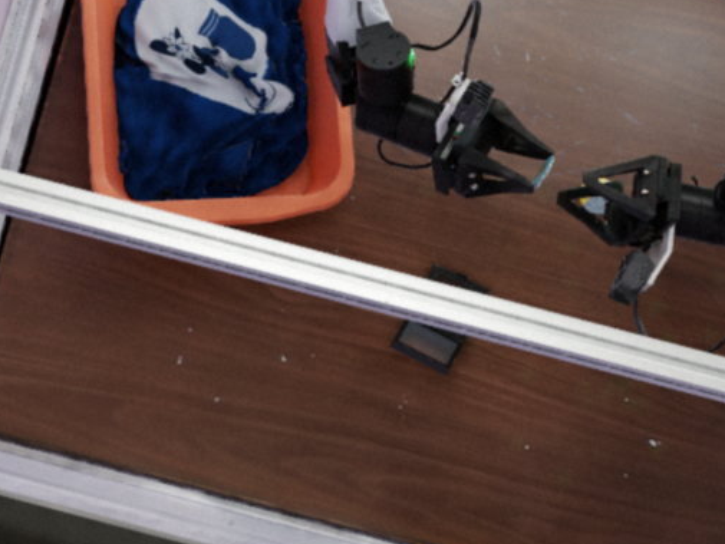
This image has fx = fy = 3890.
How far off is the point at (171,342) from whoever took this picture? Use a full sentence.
The point at (171,342) is at a depth of 4.23 metres.
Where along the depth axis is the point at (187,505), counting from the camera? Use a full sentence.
The range from the camera to the point at (187,505) is 4.20 metres.
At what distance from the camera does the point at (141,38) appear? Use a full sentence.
The camera is separated from the point at (141,38) by 4.27 metres.
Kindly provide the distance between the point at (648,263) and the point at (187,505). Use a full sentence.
The point at (187,505) lies at a distance from the point at (648,263) of about 0.58 metres.
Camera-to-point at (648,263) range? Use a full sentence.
The camera is separated from the point at (648,263) by 4.00 metres.
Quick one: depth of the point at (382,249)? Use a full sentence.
The point at (382,249) has a depth from the camera of 4.28 metres.
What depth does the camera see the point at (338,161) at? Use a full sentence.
The distance between the lens and the point at (338,161) is 4.20 metres.
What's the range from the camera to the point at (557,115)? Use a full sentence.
The image puts the point at (557,115) at a depth of 4.34 metres.
